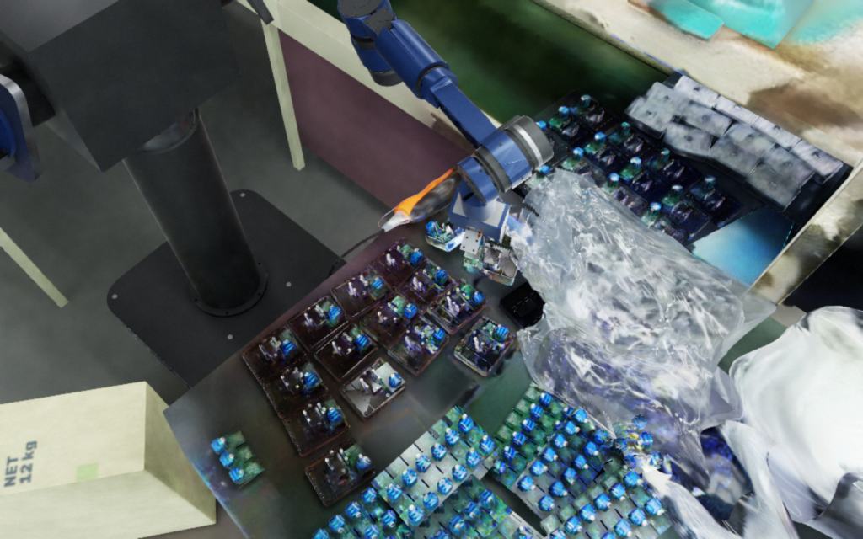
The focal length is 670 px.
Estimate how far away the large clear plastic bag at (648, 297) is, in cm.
115.2
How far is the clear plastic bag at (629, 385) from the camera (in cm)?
108.4
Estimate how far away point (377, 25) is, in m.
0.942
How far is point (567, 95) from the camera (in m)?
1.529
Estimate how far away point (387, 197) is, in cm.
212.6
